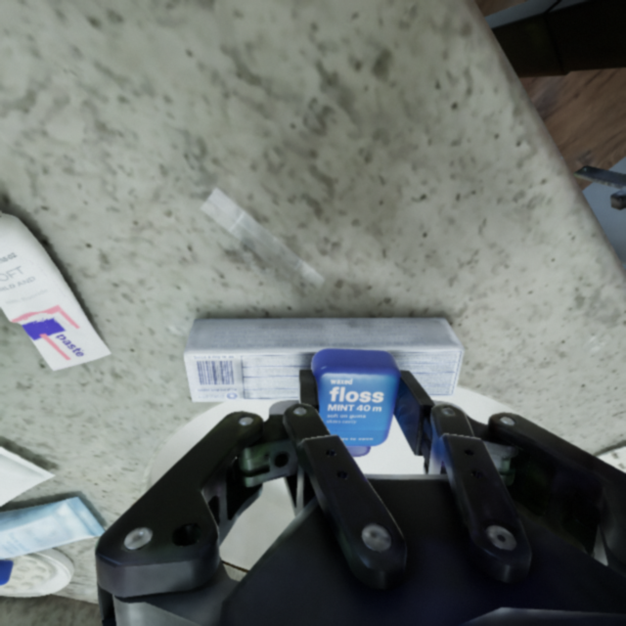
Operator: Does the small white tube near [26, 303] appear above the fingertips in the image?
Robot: yes
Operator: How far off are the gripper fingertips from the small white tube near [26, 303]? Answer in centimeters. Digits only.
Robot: 15.9
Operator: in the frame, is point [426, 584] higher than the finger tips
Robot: no
